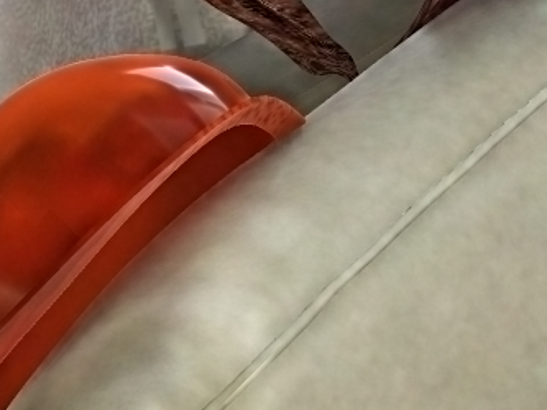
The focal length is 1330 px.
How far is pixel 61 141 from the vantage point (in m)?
0.547

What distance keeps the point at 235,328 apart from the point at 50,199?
9.9cm

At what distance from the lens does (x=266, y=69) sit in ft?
2.616

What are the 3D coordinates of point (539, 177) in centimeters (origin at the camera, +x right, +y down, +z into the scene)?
(11.6, -1.2, 59.2)

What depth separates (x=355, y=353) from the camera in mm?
524

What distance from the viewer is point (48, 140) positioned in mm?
548

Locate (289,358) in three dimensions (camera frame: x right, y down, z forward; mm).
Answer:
(6, 58, 505)

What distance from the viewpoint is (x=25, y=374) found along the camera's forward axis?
0.651m

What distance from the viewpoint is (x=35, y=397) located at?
499mm

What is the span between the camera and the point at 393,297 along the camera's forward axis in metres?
0.542

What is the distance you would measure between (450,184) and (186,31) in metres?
0.319

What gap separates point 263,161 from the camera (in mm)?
598

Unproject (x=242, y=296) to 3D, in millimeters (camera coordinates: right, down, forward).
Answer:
(-12, 35, 517)

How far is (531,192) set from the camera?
0.588 meters
